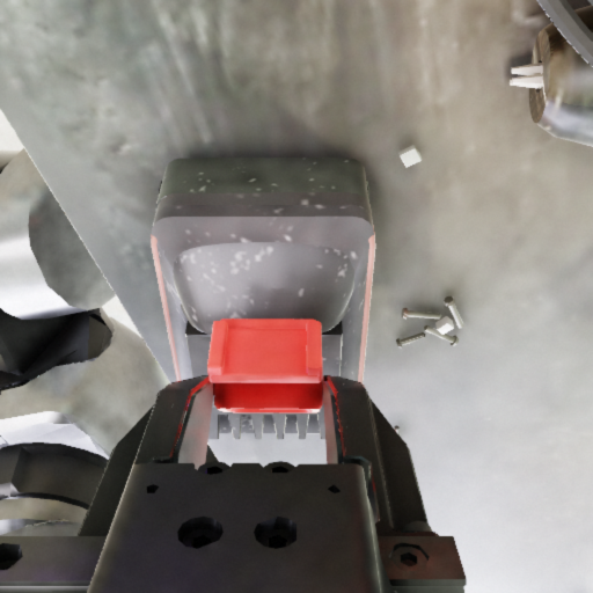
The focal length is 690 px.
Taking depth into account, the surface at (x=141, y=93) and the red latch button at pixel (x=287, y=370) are 108 millimeters apart.
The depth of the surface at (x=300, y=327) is 180 millimeters.
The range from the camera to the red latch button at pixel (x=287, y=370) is 168 millimeters.
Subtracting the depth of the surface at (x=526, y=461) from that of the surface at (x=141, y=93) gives -140 millimeters.
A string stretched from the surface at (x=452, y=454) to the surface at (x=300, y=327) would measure 205 millimeters.
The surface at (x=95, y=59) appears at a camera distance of 211 millimeters.
